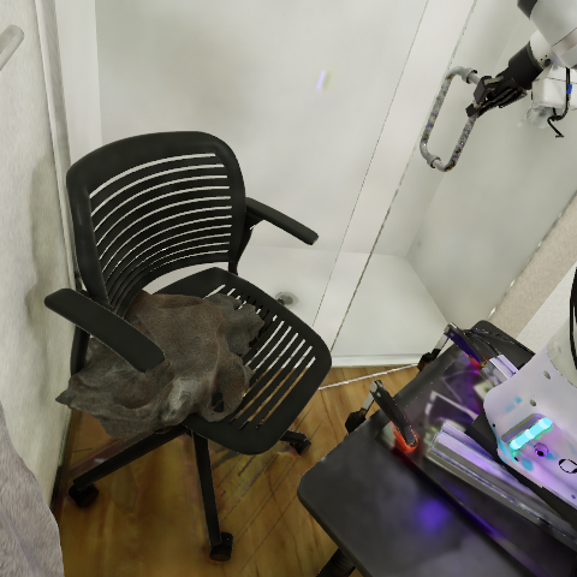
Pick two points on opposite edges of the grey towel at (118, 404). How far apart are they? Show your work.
Physical size ≈ 11.8 cm
Edges: (113, 376), (124, 437)
Apparent size = √((124 - 113)² + (437 - 376)²) = 62 px
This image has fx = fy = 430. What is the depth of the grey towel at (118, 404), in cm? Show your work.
Depth = focal length × physical size / apparent size = 430 × 11.8 / 62 = 81.8 cm
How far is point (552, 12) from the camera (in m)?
0.653
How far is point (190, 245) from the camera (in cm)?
107.2
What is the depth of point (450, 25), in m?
1.702
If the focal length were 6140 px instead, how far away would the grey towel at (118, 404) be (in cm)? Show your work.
Depth = focal length × physical size / apparent size = 6140 × 11.8 / 62 = 1168.6 cm
